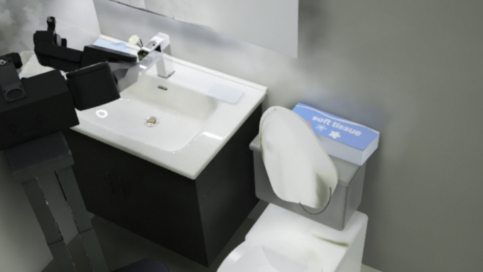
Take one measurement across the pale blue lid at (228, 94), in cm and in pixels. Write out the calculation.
Actual size ≈ 13.9 cm
Endpoints: (207, 88), (241, 98)
Size in pixels = sqrt((241 - 207)^2 + (98 - 88)^2) = 35 px
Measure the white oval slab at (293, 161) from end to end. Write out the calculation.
Actual size ≈ 40.0 cm
Endpoints: (263, 113), (322, 207)
Size in pixels = sqrt((322 - 263)^2 + (207 - 113)^2) = 111 px
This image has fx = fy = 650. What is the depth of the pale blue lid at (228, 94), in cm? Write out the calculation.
Depth = focal length * actual size / size in pixels = 650 * 13.9 / 35 = 258.1 cm
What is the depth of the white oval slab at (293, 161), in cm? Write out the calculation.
Depth = focal length * actual size / size in pixels = 650 * 40.0 / 111 = 234.2 cm
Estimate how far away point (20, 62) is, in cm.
170.9
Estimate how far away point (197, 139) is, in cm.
226.7
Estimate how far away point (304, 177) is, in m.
2.311
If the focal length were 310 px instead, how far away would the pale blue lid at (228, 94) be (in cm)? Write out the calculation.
Depth = focal length * actual size / size in pixels = 310 * 13.9 / 35 = 123.1 cm
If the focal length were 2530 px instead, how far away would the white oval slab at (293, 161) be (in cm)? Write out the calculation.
Depth = focal length * actual size / size in pixels = 2530 * 40.0 / 111 = 911.7 cm
